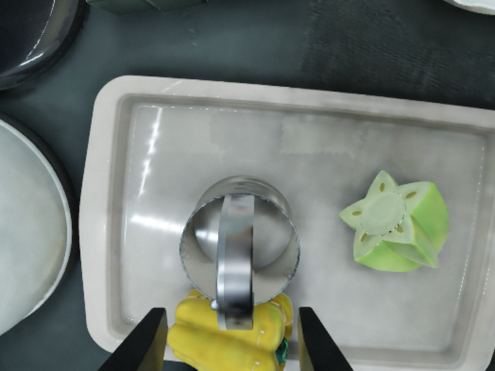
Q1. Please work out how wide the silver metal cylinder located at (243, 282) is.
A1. Around 0.06 meters, I'd say.

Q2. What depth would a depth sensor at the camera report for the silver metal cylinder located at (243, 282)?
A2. Approximately 0.14 meters.

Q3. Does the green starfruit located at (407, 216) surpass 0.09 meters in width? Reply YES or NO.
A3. NO

